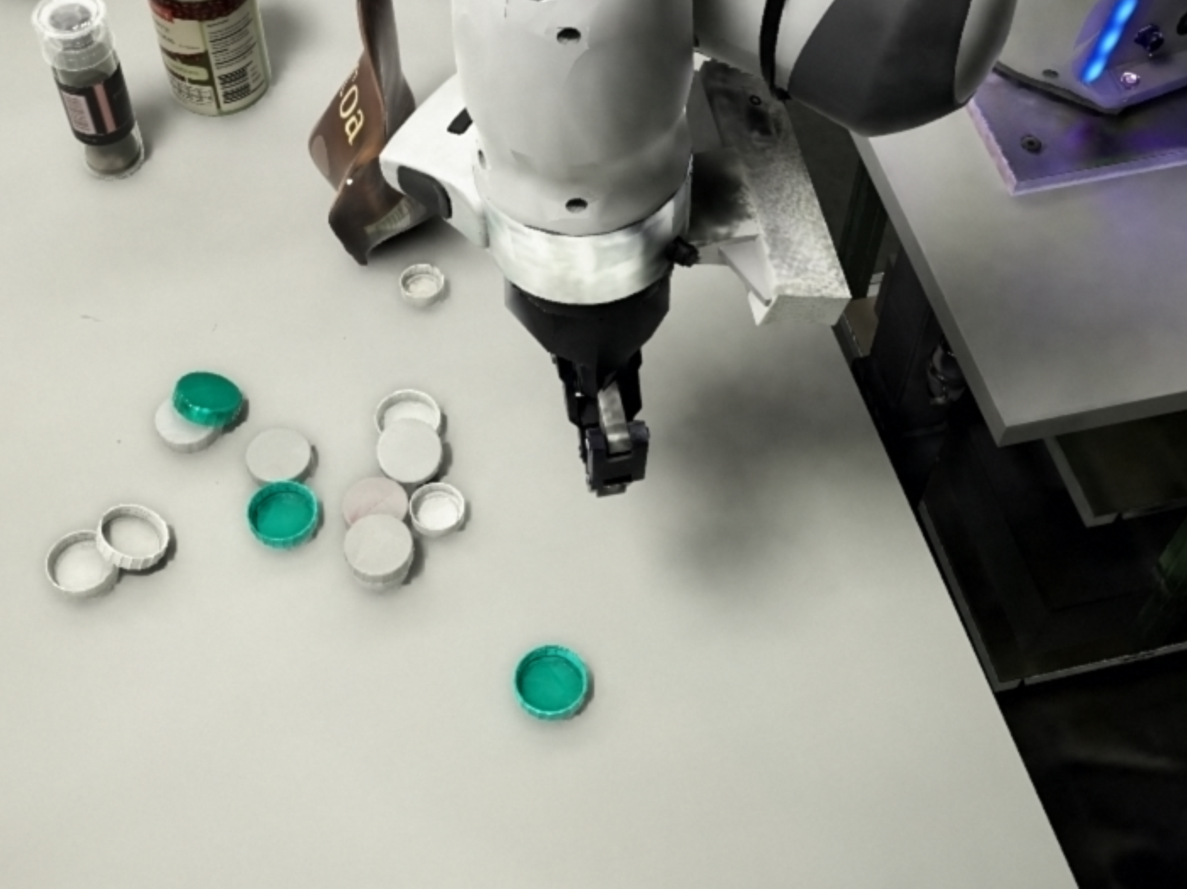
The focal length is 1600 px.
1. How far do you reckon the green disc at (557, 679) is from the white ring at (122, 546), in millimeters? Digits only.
262
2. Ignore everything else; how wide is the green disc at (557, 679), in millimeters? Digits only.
41
